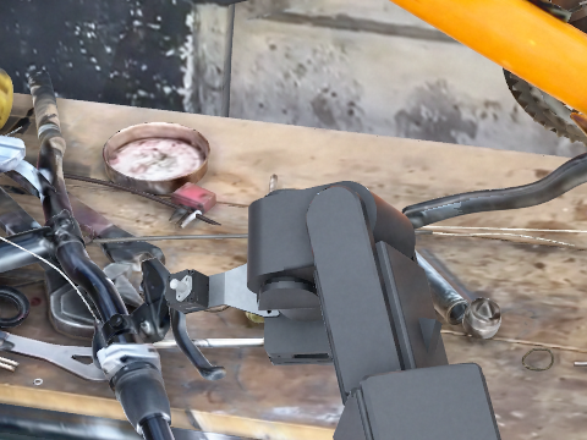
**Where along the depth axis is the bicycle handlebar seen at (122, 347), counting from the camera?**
approx. 1.72 m

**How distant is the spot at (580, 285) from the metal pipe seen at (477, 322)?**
approx. 0.13 m

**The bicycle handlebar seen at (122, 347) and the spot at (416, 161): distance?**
approx. 0.43 m

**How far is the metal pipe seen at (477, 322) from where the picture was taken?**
approx. 1.79 m

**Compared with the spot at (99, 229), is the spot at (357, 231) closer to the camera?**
yes

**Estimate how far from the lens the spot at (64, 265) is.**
approx. 1.82 m

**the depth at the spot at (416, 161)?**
approx. 2.03 m

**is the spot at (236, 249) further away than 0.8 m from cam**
yes

